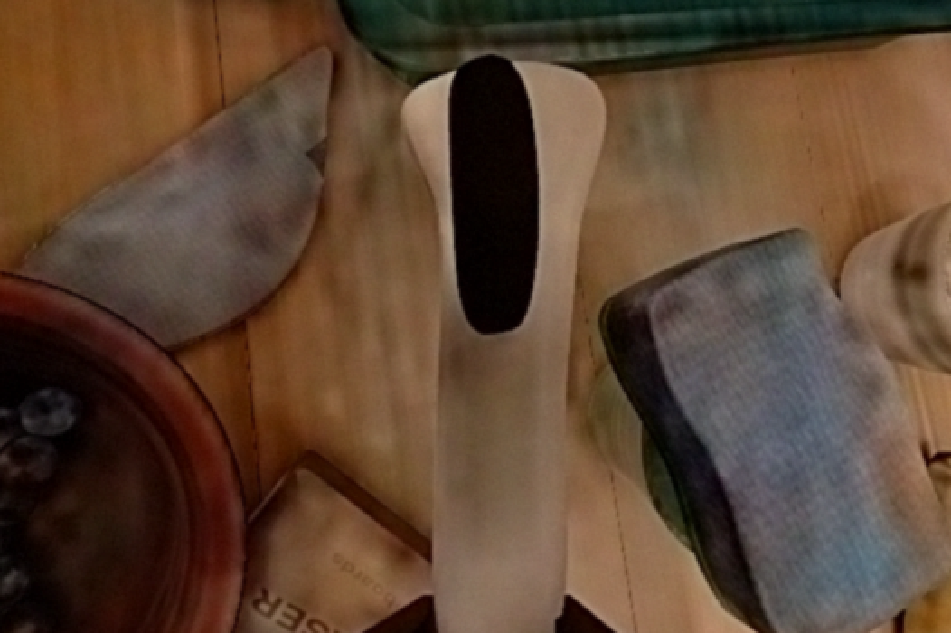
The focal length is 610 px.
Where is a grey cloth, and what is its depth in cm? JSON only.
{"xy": [219, 241], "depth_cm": 23.8}
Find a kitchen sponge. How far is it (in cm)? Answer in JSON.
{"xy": [785, 402], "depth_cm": 17.6}
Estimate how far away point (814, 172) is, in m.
0.341
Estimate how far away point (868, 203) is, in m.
0.349
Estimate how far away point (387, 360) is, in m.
0.260
